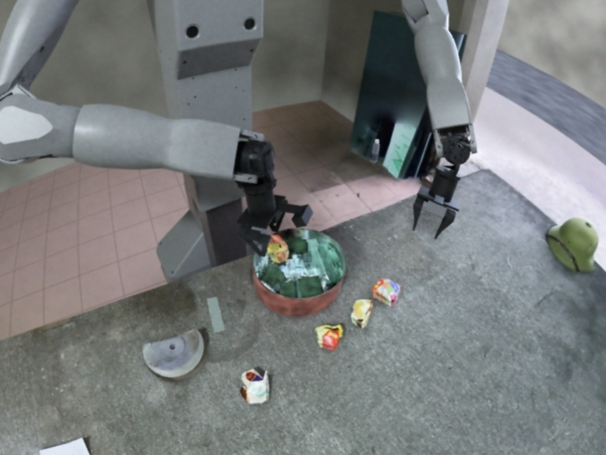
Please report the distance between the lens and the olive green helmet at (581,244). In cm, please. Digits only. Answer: 85.3
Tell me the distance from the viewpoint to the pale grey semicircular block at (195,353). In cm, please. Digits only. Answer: 61.4
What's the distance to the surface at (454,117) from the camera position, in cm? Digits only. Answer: 61.9
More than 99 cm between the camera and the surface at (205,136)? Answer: no
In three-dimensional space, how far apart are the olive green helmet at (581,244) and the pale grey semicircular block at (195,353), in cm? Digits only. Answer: 124.8
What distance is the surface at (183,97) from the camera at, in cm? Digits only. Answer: 64.5
